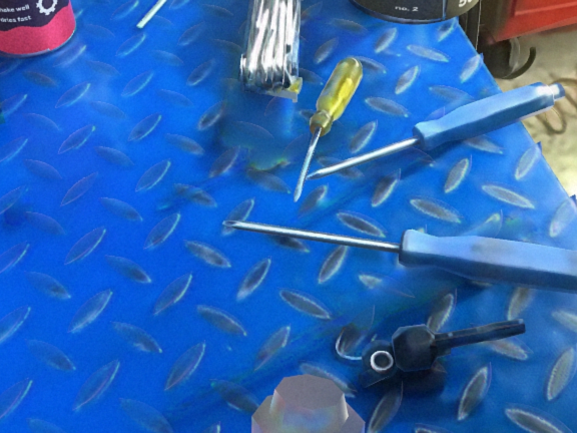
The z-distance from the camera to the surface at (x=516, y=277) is 0.423 metres.
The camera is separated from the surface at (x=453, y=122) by 0.500 metres.
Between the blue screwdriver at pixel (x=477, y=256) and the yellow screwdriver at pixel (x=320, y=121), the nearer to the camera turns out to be the blue screwdriver.
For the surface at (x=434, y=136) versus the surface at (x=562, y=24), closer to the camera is the surface at (x=434, y=136).
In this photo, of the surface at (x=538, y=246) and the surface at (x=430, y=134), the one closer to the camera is the surface at (x=538, y=246).
